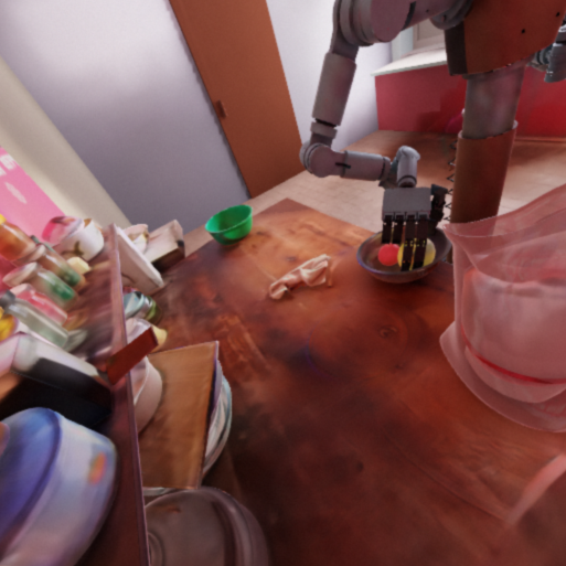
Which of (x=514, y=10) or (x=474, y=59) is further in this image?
(x=474, y=59)

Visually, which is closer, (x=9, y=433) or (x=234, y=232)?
(x=9, y=433)

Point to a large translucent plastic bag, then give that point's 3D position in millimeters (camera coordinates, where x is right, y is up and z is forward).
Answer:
[541,278], at (323, -5, 329)

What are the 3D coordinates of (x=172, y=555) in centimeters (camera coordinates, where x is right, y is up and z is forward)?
(-13.4, -33.7, 27.9)

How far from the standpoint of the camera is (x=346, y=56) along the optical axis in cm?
77.1

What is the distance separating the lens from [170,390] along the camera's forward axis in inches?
19.05

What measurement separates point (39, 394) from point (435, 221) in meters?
0.814

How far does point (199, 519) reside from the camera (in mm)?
320

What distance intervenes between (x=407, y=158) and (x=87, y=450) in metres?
0.878

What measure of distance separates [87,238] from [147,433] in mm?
678

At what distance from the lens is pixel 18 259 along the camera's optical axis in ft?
2.222

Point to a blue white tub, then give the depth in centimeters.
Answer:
(24, 488), 21.5 centimeters

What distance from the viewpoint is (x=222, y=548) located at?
0.294 metres

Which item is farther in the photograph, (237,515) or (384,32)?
(384,32)

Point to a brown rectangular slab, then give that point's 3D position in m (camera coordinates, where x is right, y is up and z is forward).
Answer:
[184, 381], at (-0.177, -0.195, 0.485)

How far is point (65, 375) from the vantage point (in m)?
0.343

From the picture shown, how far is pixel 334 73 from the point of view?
2.488 feet

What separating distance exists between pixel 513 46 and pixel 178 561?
1.196 metres

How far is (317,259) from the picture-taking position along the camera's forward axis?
0.868 meters

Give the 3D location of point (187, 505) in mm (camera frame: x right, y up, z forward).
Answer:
(-136, -324, 338)
